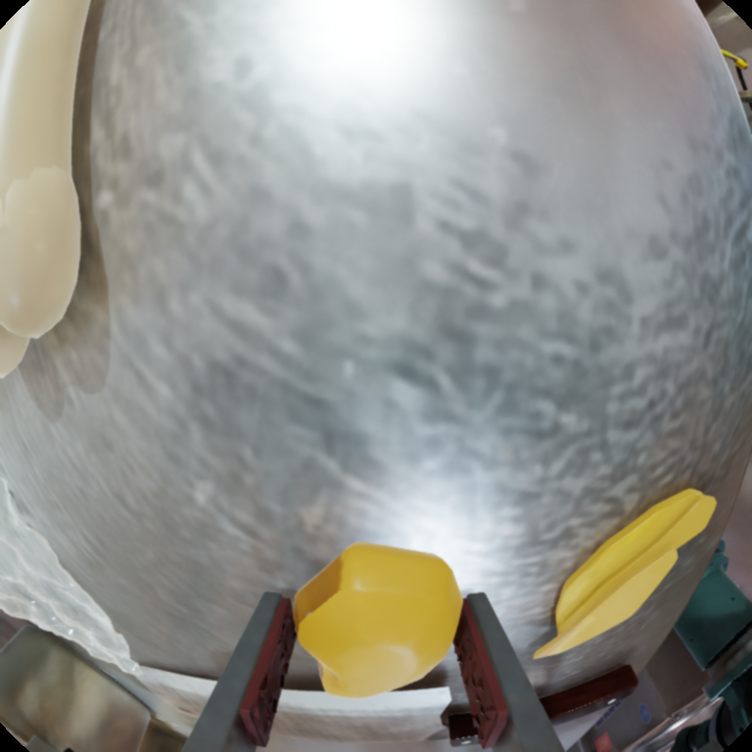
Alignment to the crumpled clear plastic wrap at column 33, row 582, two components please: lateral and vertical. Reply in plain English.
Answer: Slide 16.0 cm to the left and 2.9 cm down.
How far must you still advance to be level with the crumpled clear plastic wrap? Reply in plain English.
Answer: Roughly 0.6 cm ahead of the tips.
